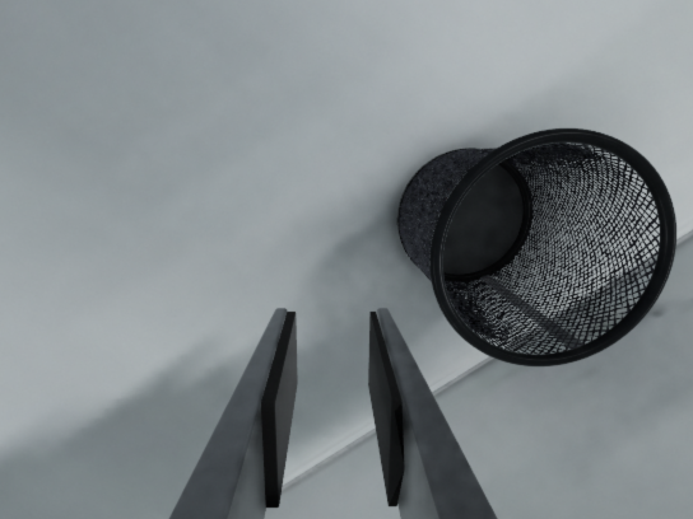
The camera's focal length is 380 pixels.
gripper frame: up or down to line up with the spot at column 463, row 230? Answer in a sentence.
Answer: In the tool frame, the vertical direction toward the spot at column 463, row 230 is up.
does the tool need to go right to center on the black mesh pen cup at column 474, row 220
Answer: Yes
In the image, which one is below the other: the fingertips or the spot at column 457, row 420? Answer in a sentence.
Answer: The spot at column 457, row 420 appears below the fingertips in the image.
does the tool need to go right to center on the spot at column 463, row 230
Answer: Yes
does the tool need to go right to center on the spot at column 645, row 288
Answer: Yes
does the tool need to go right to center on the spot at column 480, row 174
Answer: Yes
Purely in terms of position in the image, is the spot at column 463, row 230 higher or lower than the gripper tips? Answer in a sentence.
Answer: In the image, the spot at column 463, row 230 appears higher than the gripper tips.
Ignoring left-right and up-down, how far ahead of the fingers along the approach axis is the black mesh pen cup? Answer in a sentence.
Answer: Along the gripper's pointing direction, the black mesh pen cup lies ahead of the fingertips by 11 centimeters.
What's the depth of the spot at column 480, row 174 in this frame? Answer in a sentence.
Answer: The distance between the camera and the spot at column 480, row 174 comes out to 14 centimeters.
